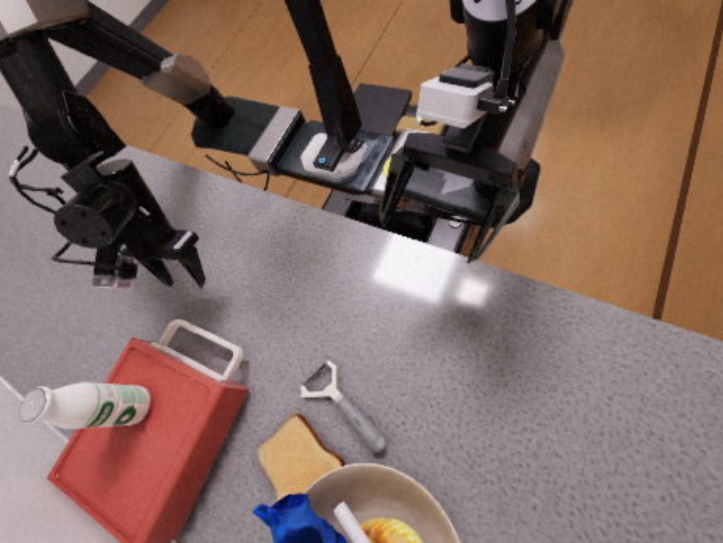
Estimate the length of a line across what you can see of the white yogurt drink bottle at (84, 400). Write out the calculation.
True size: about 5.1 cm
Endpoints: (84, 383), (84, 428)
Apparent size = 428 - 383 = 45 px
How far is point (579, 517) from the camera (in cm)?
38.7
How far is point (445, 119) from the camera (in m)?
0.248
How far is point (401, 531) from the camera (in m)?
0.389
